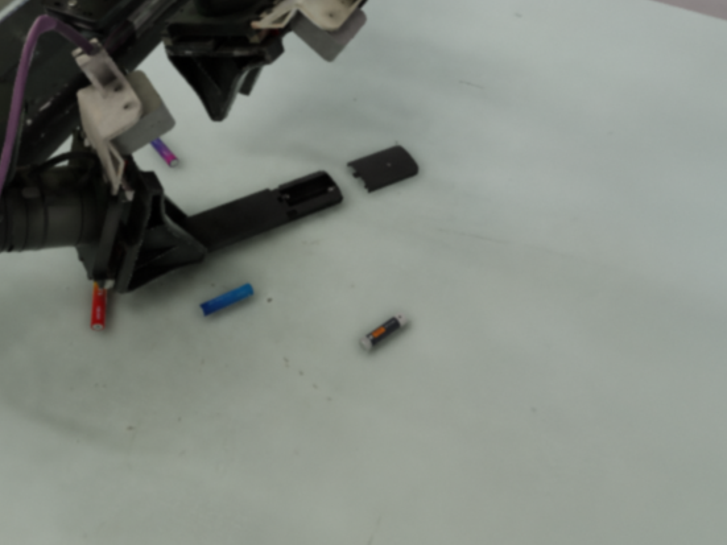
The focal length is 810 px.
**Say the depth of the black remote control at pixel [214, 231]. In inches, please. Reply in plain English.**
From the lens, the black remote control at pixel [214, 231] is about 26.0 in away.

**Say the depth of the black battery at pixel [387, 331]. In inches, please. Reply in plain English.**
From the lens, the black battery at pixel [387, 331] is about 24.3 in away.

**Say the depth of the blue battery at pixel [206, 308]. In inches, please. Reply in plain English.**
From the lens, the blue battery at pixel [206, 308] is about 24.3 in away.

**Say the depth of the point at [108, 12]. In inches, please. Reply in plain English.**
From the lens, the point at [108, 12] is about 32.2 in away.

